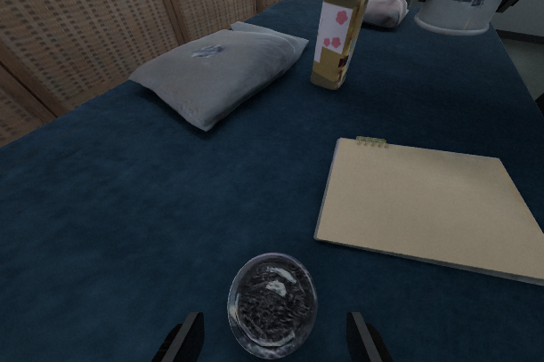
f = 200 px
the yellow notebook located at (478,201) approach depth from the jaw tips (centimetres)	10
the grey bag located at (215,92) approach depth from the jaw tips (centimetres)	19
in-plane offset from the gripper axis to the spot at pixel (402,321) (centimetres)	10 to the right, then 3 down
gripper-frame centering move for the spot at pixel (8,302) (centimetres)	22 to the left, then 2 down
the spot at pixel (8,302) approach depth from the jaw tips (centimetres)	3
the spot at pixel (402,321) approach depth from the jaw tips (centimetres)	3
